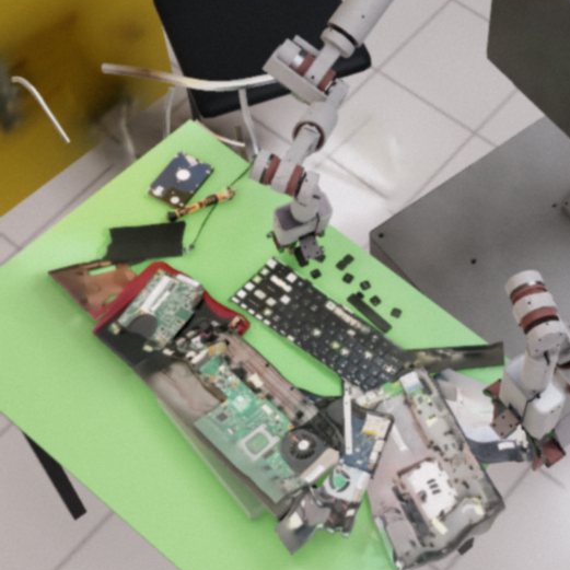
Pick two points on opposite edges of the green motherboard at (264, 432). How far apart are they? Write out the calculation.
Real size ≈ 18.0 cm
Opposite edges: (213, 474), (307, 399)
Apparent size = √((307 − 213)² + (474 − 399)²) = 120 px
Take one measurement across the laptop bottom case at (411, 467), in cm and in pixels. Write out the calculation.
Real size ≈ 28.1 cm
Opposite edges: (368, 391), (457, 549)
Apparent size = √((457 − 368)² + (549 − 391)²) = 181 px
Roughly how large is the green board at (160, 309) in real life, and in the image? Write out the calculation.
Real size ≈ 12.7 cm
Opposite edges: (140, 335), (187, 275)
Apparent size = √((187 − 140)² + (335 − 275)²) = 76 px
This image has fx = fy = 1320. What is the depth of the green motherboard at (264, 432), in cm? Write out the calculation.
Distance from the camera = focal length × real size ÷ apparent size = 1320 × 18.0 ÷ 120 = 198.0 cm
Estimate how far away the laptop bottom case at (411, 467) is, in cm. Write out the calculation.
Distance from the camera = focal length × real size ÷ apparent size = 1320 × 28.1 ÷ 181 = 204.9 cm
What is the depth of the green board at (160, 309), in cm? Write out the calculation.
Distance from the camera = focal length × real size ÷ apparent size = 1320 × 12.7 ÷ 76 = 220.6 cm
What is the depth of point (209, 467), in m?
2.02
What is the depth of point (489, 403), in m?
2.09
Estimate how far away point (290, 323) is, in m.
2.15
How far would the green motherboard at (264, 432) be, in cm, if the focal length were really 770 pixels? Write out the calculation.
Distance from the camera = focal length × real size ÷ apparent size = 770 × 18.0 ÷ 120 = 115.5 cm
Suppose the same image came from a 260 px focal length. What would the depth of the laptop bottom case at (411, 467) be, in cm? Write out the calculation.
Distance from the camera = focal length × real size ÷ apparent size = 260 × 28.1 ÷ 181 = 40.4 cm
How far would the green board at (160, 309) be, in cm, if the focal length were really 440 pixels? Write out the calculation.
Distance from the camera = focal length × real size ÷ apparent size = 440 × 12.7 ÷ 76 = 73.5 cm
